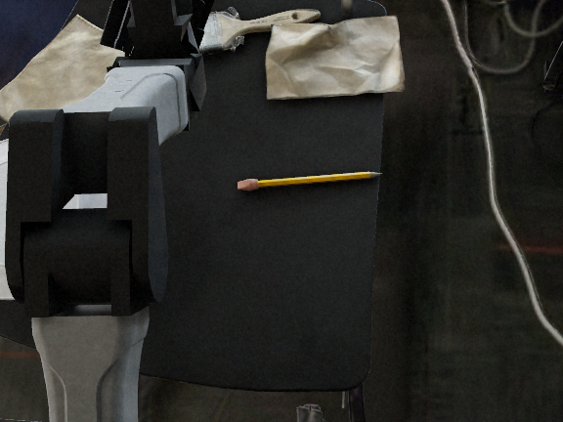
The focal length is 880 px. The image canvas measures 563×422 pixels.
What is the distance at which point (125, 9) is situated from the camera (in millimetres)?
922

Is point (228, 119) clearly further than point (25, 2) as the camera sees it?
No

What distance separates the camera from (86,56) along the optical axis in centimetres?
109.8

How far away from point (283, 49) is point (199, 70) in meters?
0.289

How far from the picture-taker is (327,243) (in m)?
0.974

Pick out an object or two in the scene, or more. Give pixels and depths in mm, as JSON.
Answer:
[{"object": "yellow pencil", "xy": [263, 184], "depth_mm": 1001}, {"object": "beige cloth", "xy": [289, 60], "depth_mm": 1065}]

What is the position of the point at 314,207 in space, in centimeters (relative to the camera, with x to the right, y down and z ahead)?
(3.7, -0.4, 99.4)

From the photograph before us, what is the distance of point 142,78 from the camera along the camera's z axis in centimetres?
69.1

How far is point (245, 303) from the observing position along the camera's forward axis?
3.124ft

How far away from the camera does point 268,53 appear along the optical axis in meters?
1.063

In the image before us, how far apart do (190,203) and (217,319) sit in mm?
144

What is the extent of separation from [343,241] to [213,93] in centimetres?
25.1

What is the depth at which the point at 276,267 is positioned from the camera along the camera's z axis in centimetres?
96.7

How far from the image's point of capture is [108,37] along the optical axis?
36.83 inches

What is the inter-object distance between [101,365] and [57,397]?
0.035 meters

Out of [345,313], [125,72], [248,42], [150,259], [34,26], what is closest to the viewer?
[150,259]

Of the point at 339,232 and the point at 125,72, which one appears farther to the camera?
the point at 339,232

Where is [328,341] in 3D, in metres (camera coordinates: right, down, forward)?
(0.050, 0.138, 0.927)
